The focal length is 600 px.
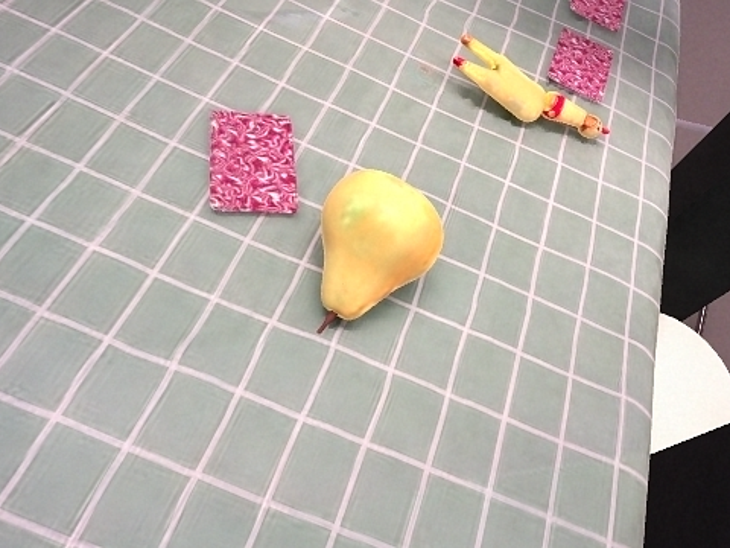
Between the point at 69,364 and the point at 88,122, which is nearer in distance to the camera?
the point at 69,364

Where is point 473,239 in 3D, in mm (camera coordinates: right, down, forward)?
(79, -25, 431)

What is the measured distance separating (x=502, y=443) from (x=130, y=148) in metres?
0.304

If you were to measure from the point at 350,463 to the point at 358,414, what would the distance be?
0.028 metres

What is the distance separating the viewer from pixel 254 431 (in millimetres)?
332

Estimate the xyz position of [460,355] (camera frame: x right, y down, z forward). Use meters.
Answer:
(0.061, 0.052, 0.381)

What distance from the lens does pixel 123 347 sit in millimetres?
339

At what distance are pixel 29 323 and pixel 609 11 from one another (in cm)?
60.2

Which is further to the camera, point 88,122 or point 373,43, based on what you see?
point 373,43

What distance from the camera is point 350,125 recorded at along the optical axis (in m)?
0.462

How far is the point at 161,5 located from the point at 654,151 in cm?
43.6

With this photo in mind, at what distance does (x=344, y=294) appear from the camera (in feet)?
1.152

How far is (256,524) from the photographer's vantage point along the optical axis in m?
0.310

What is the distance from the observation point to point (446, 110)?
19.56 inches

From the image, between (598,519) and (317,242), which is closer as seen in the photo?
(598,519)

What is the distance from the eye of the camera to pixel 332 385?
1.155 ft

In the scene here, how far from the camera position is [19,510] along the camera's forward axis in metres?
0.292
